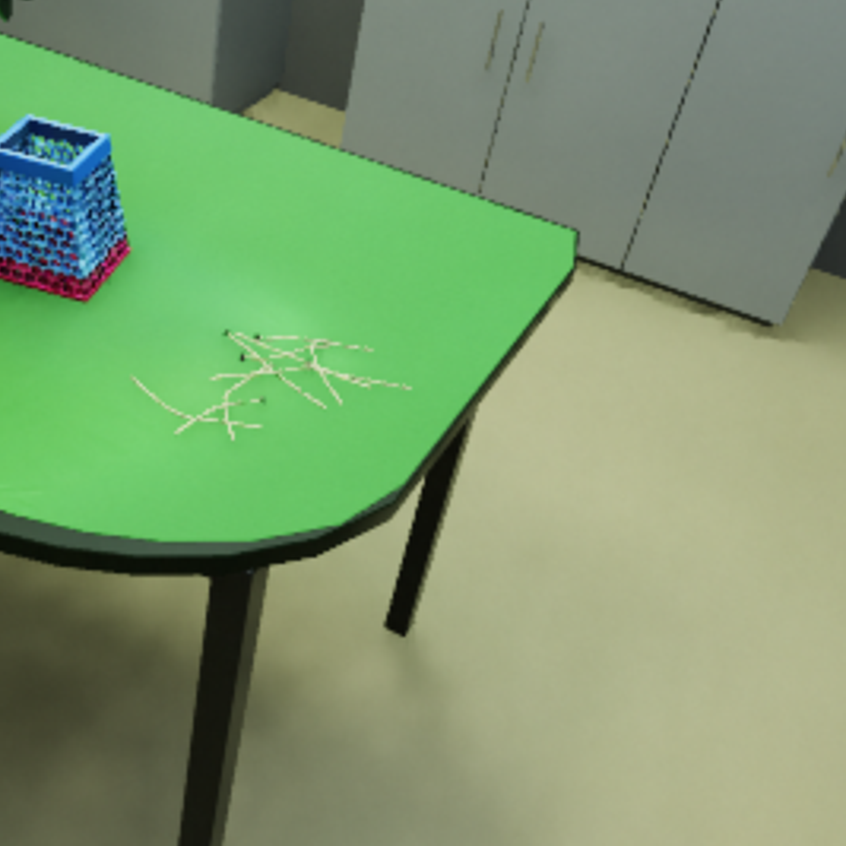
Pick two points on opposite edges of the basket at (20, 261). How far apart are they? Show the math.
True size ≈ 17.1 cm
Edges: (35, 288), (75, 127)
Size in pixels = √((75 − 35)² + (288 − 127)²) = 166 px
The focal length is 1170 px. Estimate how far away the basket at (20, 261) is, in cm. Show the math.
Depth = focal length × true size / size in pixels = 1170 × 17.1 / 166 = 120.5 cm
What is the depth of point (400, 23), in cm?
283.0
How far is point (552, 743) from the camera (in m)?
1.824
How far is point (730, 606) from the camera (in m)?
2.100
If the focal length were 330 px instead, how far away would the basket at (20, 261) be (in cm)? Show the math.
Depth = focal length × true size / size in pixels = 330 × 17.1 / 166 = 34.0 cm
